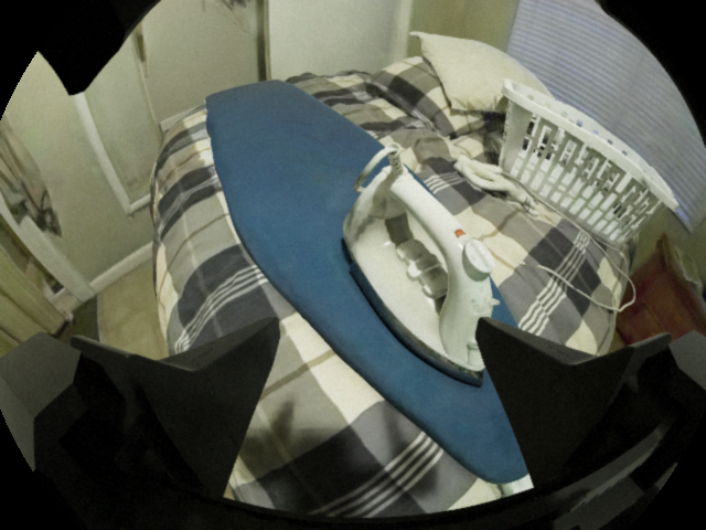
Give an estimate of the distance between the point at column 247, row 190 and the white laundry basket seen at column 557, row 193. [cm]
85
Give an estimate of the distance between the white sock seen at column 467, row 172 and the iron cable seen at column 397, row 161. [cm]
39
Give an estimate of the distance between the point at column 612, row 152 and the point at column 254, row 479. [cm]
84
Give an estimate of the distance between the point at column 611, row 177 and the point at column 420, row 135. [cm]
134
